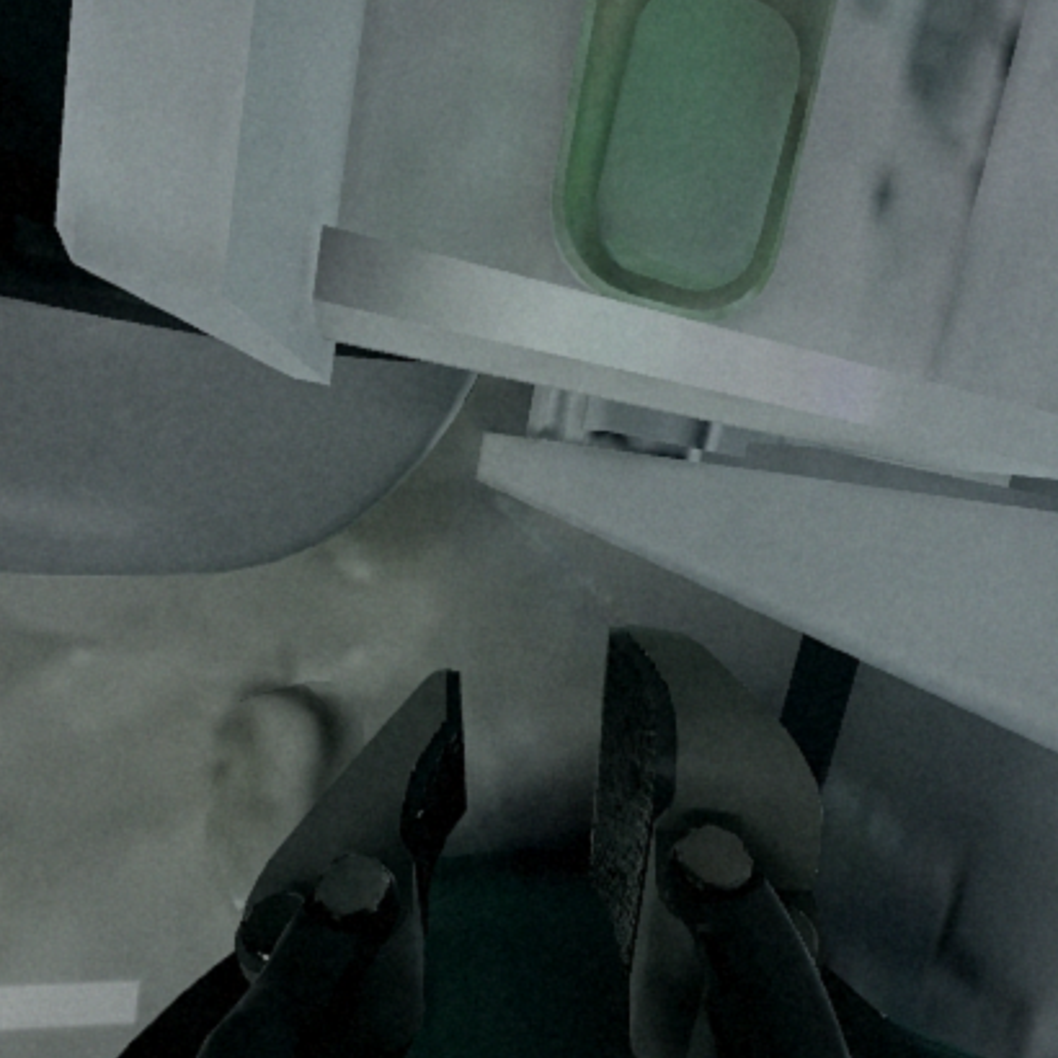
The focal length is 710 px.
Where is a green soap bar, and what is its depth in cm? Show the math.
Pixel: (685, 96)
Edges: (614, 120), (778, 156)
Apparent size = √((778 − 614)² + (156 − 120)²) = 168 px
Physical size ≈ 5.3 cm
Depth = focal length × physical size / apparent size = 710 × 5.3 / 168 = 22.4 cm
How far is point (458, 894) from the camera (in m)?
0.723
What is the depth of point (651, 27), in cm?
20.5
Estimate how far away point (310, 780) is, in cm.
73.5
